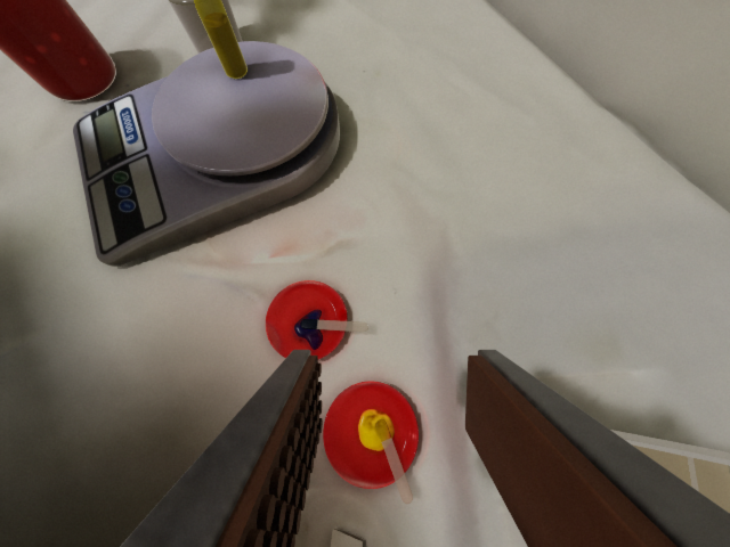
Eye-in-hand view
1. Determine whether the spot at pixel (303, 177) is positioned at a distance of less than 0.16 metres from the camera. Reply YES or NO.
NO
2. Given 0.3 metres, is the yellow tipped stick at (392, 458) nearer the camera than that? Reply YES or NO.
YES
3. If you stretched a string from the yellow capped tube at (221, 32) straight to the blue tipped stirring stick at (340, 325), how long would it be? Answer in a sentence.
Between the yellow capped tube at (221, 32) and the blue tipped stirring stick at (340, 325), the distance is 0.230 metres.
